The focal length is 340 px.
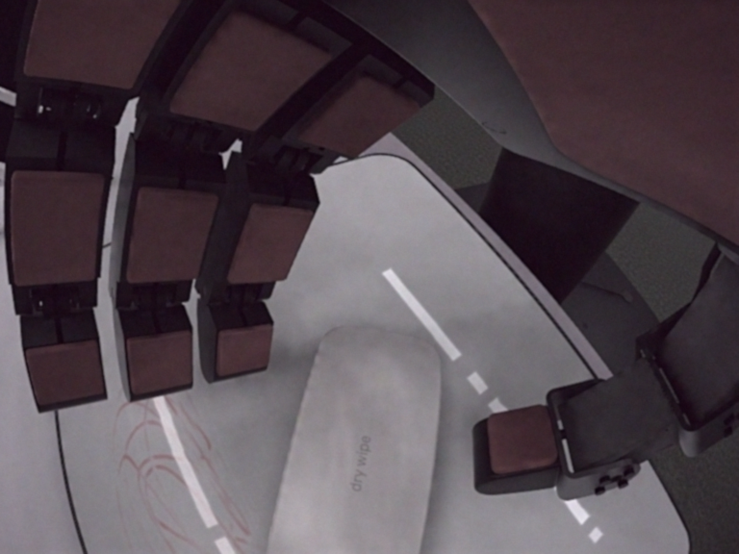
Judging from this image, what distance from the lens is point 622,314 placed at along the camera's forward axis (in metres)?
0.539

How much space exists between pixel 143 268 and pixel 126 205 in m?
0.019

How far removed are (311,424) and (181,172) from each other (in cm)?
10.1

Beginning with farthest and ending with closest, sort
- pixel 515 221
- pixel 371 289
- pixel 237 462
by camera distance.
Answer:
pixel 515 221, pixel 371 289, pixel 237 462

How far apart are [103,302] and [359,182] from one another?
0.666 feet

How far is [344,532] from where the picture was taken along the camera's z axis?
99 mm

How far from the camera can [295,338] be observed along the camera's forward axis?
0.175 metres

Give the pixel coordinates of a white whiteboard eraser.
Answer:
(338, 440)

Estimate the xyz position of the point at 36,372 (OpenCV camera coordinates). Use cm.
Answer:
(-9.2, 2.6, 6.0)

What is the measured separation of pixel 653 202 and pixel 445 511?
14.4 centimetres

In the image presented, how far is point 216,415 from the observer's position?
146 millimetres

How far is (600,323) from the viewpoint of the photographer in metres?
0.523

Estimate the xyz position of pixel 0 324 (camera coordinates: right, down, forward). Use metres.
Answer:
(-0.295, 0.038, 0.158)

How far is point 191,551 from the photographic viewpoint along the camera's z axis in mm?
104

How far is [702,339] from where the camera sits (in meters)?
0.067

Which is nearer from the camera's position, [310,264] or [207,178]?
[207,178]

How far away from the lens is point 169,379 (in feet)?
0.333

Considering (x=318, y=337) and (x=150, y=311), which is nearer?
(x=150, y=311)
